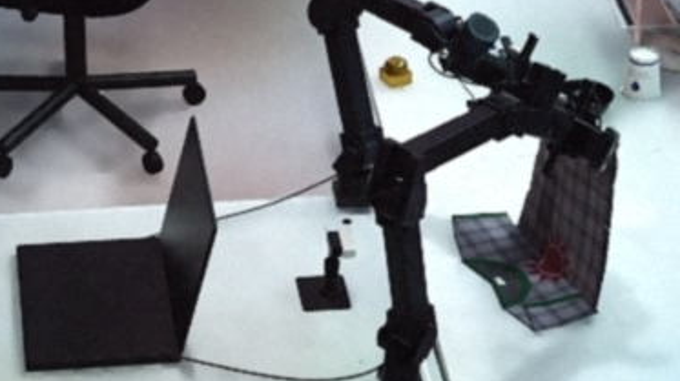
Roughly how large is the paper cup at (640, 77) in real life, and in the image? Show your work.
True size ≈ 10.7 cm
Edge pixels: (640, 47), (640, 102)
Size in pixels = 102 − 47 = 55 px
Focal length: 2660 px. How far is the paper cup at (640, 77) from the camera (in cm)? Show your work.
Distance = focal length × true size ÷ size in pixels = 2660 × 10.7 ÷ 55 = 517.5 cm
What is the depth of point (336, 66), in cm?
474.5
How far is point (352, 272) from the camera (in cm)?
467.3
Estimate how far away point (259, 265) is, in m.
4.69
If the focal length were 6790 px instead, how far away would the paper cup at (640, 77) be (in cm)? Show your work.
Distance = focal length × true size ÷ size in pixels = 6790 × 10.7 ÷ 55 = 1321.0 cm
